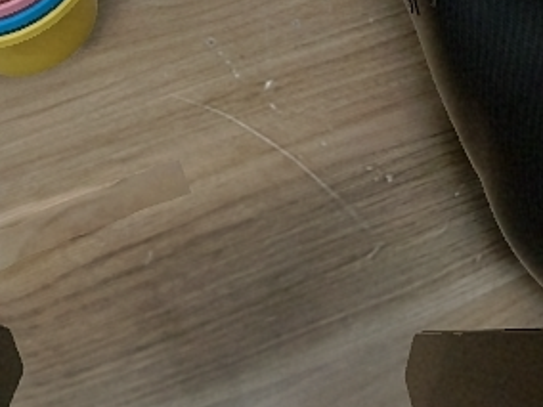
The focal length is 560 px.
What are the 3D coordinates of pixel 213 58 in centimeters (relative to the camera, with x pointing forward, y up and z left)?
(27.2, 7.2, 2.9)

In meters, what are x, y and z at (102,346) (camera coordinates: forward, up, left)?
(0.227, -0.061, 0.072)

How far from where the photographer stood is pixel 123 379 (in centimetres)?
22.3

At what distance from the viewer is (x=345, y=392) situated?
226mm

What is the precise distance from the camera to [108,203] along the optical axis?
0.246 meters

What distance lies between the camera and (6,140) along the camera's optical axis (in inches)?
9.97

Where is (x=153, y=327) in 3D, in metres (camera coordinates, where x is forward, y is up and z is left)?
(0.231, -0.053, 0.050)

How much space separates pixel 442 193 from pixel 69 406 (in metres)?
0.193

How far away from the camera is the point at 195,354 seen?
228 mm

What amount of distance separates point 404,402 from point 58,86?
0.726ft

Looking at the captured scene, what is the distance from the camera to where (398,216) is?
25.1 centimetres

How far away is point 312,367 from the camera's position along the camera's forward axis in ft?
0.751

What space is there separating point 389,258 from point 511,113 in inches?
3.60

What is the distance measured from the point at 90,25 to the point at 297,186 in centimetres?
13.5

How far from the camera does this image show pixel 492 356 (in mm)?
63

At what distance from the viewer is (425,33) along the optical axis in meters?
0.214
